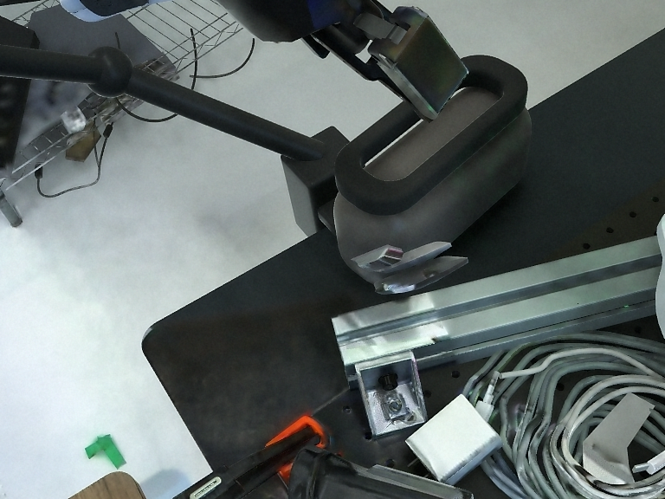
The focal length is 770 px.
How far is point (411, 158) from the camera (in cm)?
56.4
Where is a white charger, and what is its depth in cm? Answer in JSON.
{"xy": [440, 437], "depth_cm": 49.0}
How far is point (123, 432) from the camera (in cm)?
138.1
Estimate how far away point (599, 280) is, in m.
0.546
